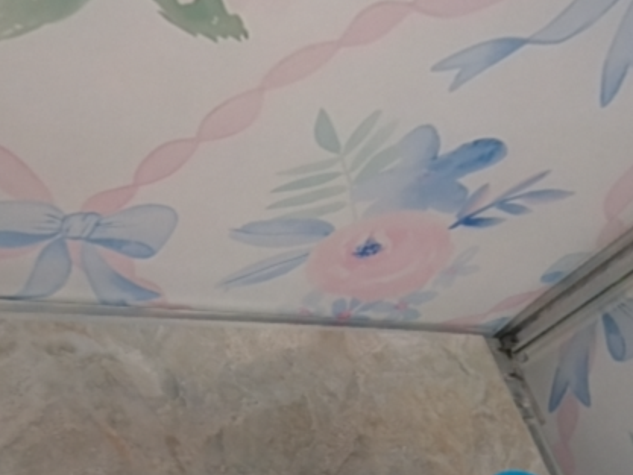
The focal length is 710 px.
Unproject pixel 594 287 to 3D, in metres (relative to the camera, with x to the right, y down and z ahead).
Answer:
(0.256, 0.053, 0.741)

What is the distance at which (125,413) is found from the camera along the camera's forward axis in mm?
500

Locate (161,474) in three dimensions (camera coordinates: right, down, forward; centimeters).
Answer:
(-11.2, 17.1, 48.6)

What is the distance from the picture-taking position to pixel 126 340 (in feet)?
1.772

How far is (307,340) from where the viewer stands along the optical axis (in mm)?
641

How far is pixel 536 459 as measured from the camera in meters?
0.697

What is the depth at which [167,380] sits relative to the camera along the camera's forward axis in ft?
1.763

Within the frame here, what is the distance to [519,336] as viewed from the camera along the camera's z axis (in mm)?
803

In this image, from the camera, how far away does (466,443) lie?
2.172 ft

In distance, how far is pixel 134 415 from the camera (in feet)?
1.651

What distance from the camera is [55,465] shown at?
1.471ft
